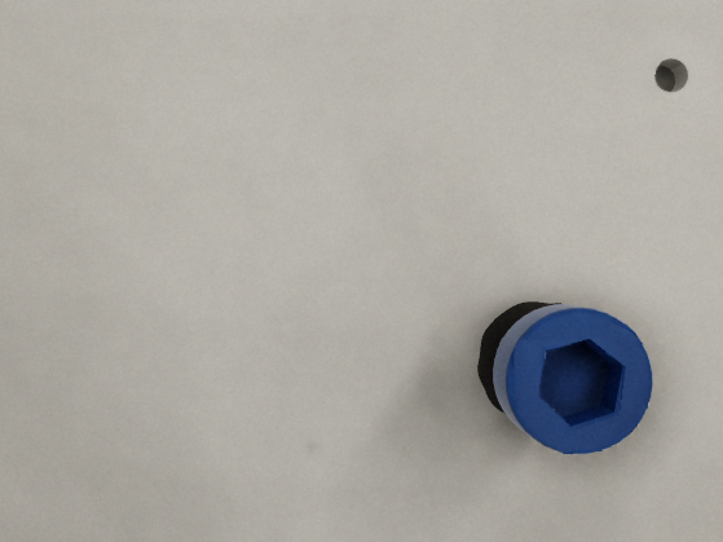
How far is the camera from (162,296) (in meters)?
0.127

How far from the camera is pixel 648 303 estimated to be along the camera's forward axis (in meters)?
0.129

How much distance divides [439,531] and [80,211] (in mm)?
49

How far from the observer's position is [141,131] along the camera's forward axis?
0.415 feet

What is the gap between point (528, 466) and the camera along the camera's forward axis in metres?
0.129

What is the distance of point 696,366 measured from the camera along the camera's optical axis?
13.0cm

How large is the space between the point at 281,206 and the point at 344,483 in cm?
2.9

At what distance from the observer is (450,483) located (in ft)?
0.422

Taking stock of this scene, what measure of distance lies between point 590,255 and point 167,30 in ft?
0.159

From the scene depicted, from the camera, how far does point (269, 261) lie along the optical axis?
0.127 metres

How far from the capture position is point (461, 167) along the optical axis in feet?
0.421

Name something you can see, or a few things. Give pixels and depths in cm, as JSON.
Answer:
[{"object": "small blue fastener", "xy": [572, 351], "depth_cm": 11.5}]

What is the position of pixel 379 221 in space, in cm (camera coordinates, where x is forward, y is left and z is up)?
(12.8, -0.2, 0.5)

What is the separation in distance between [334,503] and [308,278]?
23 mm

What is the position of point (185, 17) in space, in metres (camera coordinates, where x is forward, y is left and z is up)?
(0.127, 0.018, 0.026)
